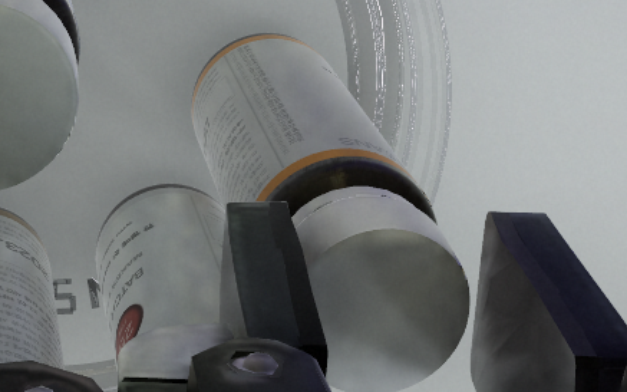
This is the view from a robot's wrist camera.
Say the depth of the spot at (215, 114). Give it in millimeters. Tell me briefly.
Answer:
The depth of the spot at (215, 114) is 214 mm.
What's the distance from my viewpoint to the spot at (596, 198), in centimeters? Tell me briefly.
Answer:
The spot at (596, 198) has a depth from the camera of 26.3 cm.
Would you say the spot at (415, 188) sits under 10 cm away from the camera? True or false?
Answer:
false
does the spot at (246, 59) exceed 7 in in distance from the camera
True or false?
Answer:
true
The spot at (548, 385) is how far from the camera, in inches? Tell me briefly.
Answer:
The spot at (548, 385) has a depth from the camera of 5.8 in.
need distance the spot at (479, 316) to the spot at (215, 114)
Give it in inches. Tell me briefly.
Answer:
Going straight from the spot at (479, 316) to the spot at (215, 114) covers 2.4 in.
